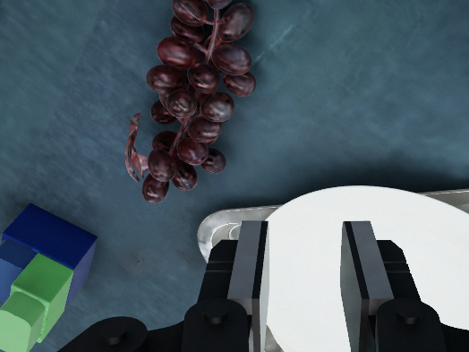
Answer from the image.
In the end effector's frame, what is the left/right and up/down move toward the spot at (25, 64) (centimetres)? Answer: 18.7 to the left; 2.3 down
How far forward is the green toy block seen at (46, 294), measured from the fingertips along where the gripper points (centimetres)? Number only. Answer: 26.6
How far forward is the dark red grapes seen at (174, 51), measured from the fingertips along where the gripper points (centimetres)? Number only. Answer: 22.5
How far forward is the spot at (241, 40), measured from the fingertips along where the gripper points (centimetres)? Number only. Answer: 24.7
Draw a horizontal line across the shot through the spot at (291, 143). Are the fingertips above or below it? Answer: below
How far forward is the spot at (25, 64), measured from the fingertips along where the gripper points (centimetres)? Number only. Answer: 30.0
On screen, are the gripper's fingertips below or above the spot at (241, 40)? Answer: below
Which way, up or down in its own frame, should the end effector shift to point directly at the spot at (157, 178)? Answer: down
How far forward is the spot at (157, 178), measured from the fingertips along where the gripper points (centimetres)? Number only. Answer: 21.8
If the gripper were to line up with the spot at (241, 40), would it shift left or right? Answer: left
